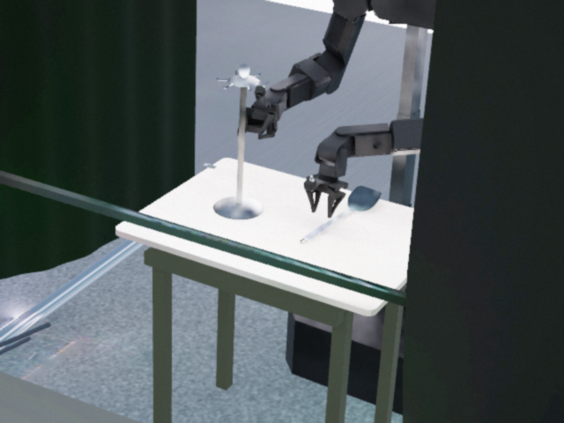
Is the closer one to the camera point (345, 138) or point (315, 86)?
point (345, 138)

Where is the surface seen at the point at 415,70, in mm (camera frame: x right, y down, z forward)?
(403, -427, 3482)

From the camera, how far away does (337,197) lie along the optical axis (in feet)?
10.36

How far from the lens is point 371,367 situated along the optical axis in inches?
143.26

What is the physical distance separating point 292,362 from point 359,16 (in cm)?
117.3

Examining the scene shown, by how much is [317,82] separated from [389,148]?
49.6 centimetres

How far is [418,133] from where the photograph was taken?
312.0 cm

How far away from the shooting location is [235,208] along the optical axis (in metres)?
3.30

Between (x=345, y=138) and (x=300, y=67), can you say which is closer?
(x=345, y=138)

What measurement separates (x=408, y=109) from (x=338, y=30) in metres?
0.33

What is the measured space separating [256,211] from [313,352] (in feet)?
2.14

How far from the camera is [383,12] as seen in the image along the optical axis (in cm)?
331.5

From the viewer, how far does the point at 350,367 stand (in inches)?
145.07

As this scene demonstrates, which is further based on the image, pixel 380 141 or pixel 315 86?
pixel 315 86

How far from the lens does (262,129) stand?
330.8cm

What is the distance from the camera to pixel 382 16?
10.894 ft

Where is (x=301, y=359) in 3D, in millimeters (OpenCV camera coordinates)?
(65, 487, 3779)
